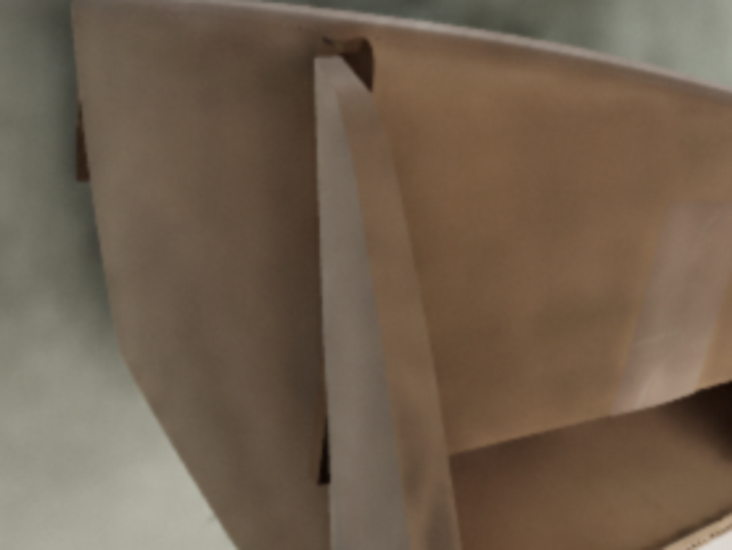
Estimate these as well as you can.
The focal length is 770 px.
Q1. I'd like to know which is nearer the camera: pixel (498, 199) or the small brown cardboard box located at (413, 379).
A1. The small brown cardboard box located at (413, 379).

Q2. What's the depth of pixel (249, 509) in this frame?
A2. 13.2cm.

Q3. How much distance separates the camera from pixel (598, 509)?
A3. 18.2cm.

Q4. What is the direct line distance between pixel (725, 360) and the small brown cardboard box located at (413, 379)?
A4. 11.3cm.

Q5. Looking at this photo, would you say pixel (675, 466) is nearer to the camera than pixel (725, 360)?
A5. No.

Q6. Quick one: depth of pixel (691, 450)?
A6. 21.5cm.

